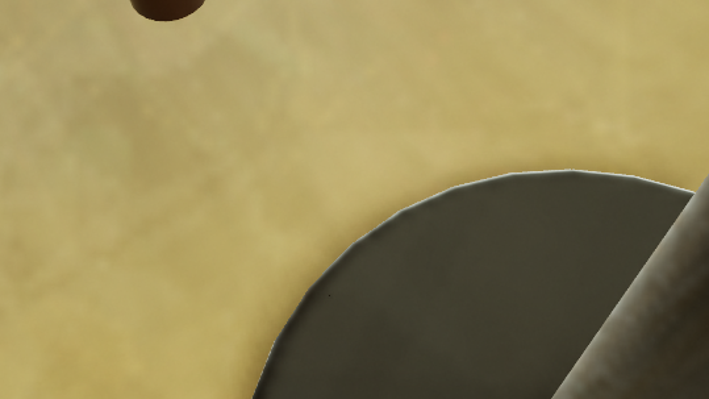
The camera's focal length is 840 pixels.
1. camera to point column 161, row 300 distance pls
about 31.4 centimetres
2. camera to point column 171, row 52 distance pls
about 37.2 centimetres
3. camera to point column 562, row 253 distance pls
about 29.9 centimetres
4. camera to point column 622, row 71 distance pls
about 36.5 centimetres
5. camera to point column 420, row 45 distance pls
about 37.3 centimetres
